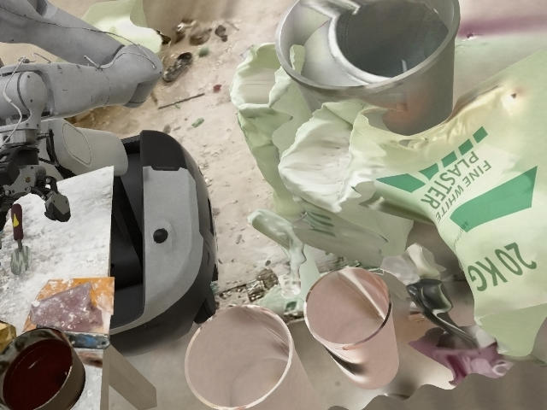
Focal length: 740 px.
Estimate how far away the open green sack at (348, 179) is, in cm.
205.2
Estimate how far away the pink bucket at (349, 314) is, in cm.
197.6
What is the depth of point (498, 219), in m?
1.829
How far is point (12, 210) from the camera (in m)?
1.751
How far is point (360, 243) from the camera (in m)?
2.085
